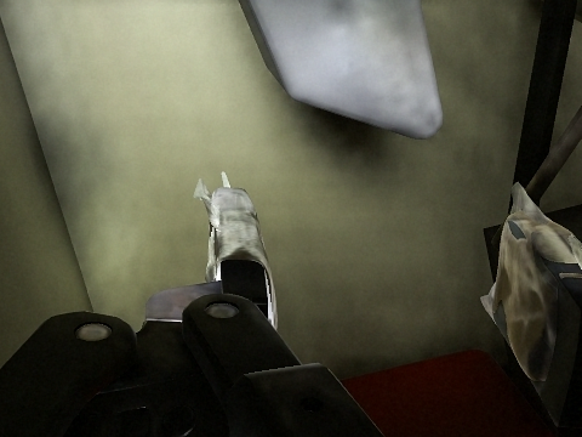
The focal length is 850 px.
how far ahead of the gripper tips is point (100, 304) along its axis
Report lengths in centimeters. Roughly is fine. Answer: 11 cm
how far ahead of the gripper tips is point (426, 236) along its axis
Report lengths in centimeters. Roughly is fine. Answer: 11 cm
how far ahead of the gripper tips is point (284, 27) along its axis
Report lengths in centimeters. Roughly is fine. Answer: 3 cm
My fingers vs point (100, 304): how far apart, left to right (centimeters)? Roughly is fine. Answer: 7 cm left
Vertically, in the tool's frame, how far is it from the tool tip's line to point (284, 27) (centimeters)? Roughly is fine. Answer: 4 cm up
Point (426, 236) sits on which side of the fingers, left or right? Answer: right
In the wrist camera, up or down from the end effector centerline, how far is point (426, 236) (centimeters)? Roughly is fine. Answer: 5 cm down
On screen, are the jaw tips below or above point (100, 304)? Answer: above
